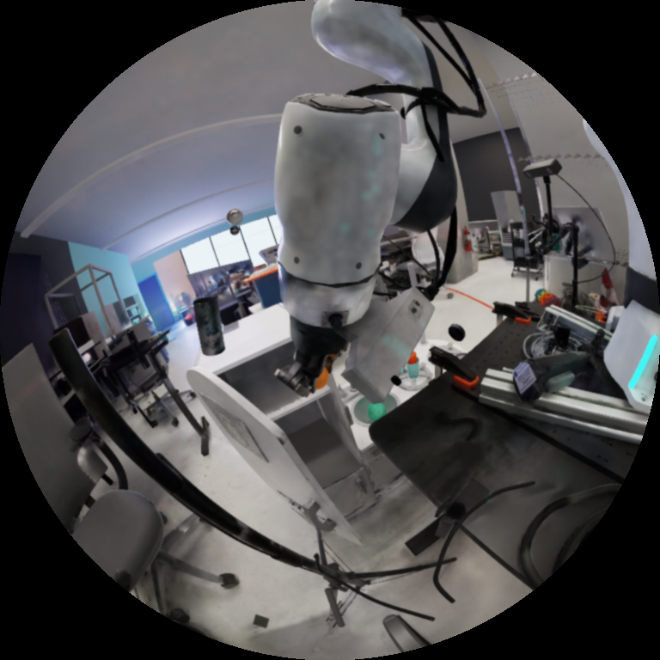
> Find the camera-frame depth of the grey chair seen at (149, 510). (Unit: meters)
0.381 m
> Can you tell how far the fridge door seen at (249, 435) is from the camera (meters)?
0.225 m
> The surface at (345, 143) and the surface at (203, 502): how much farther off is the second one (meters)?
0.030 m
